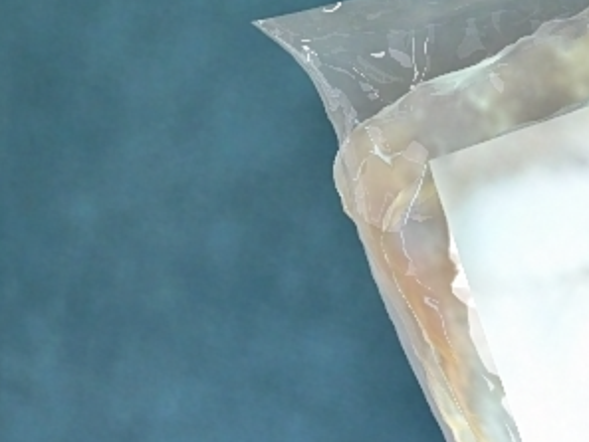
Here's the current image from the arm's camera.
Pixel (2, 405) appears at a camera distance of 13 inches.
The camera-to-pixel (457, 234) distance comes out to 9 inches.
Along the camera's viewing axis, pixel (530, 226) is 9 inches out.
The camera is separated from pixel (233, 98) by 12 inches.
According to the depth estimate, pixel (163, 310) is 12 inches from the camera.
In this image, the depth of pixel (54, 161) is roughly 12 inches.
